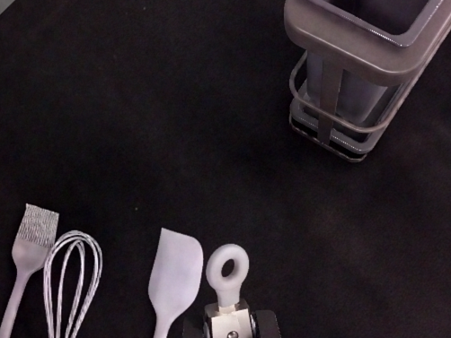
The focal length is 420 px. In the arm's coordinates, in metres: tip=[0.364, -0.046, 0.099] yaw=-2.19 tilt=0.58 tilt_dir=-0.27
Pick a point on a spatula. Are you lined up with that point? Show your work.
Spatula: at (170, 285)
Going straight down, the gripper lands at: (263, 293)
Gap right in the image ≈ -0.071 m
Gap up in the image ≈ 0.011 m
Image right, in the arm's axes = (cos(yaw), sin(yaw)) = (cos(-2.19), sin(-2.19)) = (-0.580, -0.814)
Image up, in the arm's axes = (-sin(yaw), cos(yaw)) = (0.814, -0.580)
Move = gap right × image right + gap up × image up = -0.071 × (-0.580, -0.814) + 0.011 × (0.814, -0.580) = (0.050, 0.051) m
Goal = tip + move = (0.364, -0.046) + (0.050, 0.051) = (0.414, 0.005) m
Length of the move = √(0.050² + 0.051²) = 0.071 m
Lined up (within 0.02 m)? 0.071 ≥ 0.02, so no
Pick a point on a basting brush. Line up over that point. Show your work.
Basting brush: at (38, 226)
Going straight down, the gripper lands at: (263, 293)
Gap right in the image ≈ -0.184 m
Gap up in the image ≈ 0.065 m
Image right, in the arm's axes = (cos(yaw), sin(yaw)) = (cos(-2.19), sin(-2.19)) = (-0.580, -0.814)
Image up, in the arm's axes = (-sin(yaw), cos(yaw)) = (0.814, -0.580)
Move = gap right × image right + gap up × image up = -0.184 × (-0.580, -0.814) + 0.065 × (0.814, -0.580) = (0.160, 0.112) m
Goal = tip + move = (0.364, -0.046) + (0.160, 0.112) = (0.524, 0.066) m
Length of the move = √(0.160² + 0.112²) = 0.195 m
Lined up before the move (within 0.02 m)? 0.195 ≥ 0.02, so no
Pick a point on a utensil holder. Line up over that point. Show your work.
Utensil holder: at (298, 17)
Going straight down, the gripper lands at: (263, 293)
Gap right in the image ≈ 0.042 m
Gap up in the image ≈ 0.126 m
Image right, in the arm's axes = (cos(yaw), sin(yaw)) = (cos(-2.19), sin(-2.19)) = (-0.580, -0.814)
Image up, in the arm's axes = (-sin(yaw), cos(yaw)) = (0.814, -0.580)
Move = gap right × image right + gap up × image up = 0.042 × (-0.580, -0.814) + 0.126 × (0.814, -0.580) = (0.078, -0.107) m
Goal = tip + move = (0.364, -0.046) + (0.078, -0.107) = (0.442, -0.153) m
Length of the move = √(0.078² + (-0.107)²) = 0.132 m
Lined up before the move (within 0.02 m)? 0.132 ≥ 0.02, so no
